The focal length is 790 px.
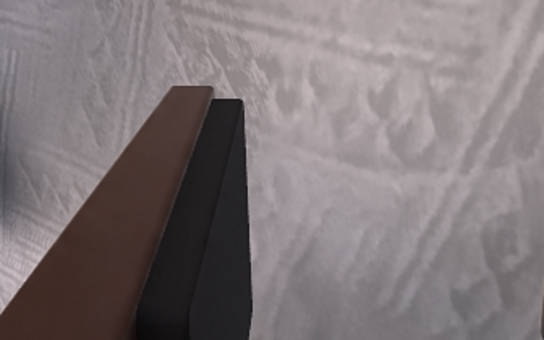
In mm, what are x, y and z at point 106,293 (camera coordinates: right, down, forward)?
(-9, 7, 46)

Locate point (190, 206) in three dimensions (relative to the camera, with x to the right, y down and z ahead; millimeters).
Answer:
(-6, 3, 57)

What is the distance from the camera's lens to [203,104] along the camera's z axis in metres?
0.07

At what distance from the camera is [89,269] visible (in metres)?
0.05

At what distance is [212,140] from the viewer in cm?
6.8

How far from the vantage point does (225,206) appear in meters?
0.06

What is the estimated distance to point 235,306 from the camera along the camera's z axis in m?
0.07

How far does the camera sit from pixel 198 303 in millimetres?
49

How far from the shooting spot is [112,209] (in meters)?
0.06

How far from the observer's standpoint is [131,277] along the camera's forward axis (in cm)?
4.8

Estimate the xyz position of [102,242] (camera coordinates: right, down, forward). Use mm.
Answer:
(-11, 5, 52)

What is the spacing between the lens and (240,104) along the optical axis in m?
0.08
